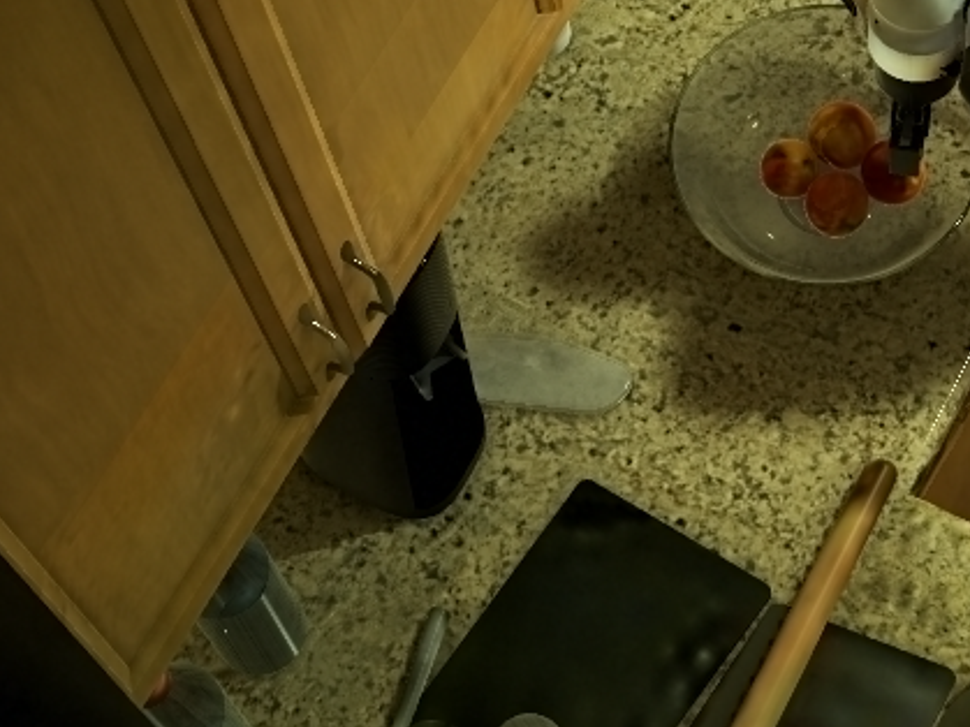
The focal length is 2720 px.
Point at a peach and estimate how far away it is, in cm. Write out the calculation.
Pixel: (841, 128)
Edges: (808, 135), (877, 135)
Span in the image = 877 - 808 = 69 px
Physical span ≈ 6.5 cm
Depth = focal length × physical span / span in the image = 2720 × 6.5 / 69 = 256.2 cm
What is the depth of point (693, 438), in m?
2.522
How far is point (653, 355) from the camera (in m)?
2.563
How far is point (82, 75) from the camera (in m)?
1.484
